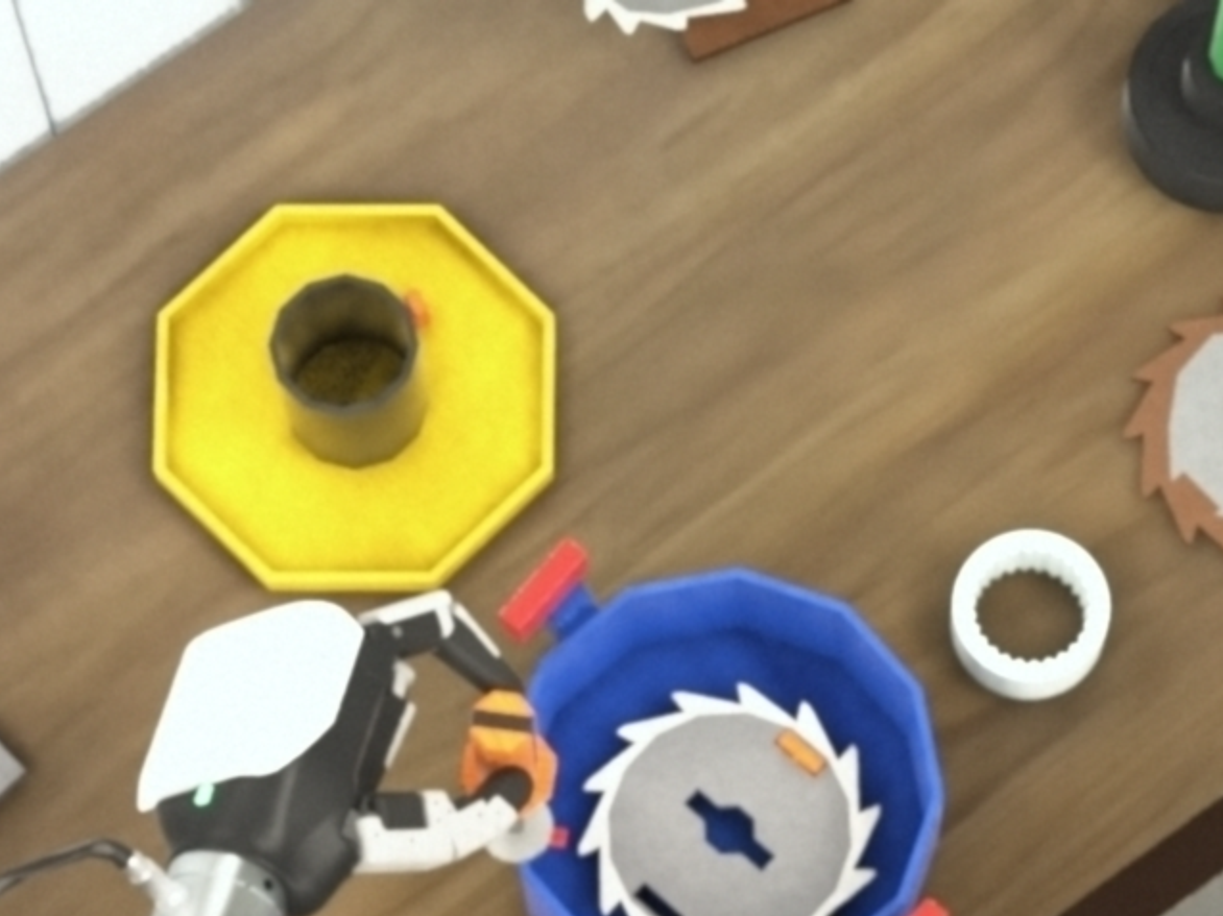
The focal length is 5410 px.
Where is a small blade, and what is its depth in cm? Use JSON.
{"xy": [694, 876], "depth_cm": 234.6}
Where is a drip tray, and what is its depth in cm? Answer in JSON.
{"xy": [454, 415], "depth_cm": 242.2}
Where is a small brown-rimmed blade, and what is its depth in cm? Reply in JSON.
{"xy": [1172, 427], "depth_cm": 242.5}
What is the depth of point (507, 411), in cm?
242.3
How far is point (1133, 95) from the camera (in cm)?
242.7
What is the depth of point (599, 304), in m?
2.442
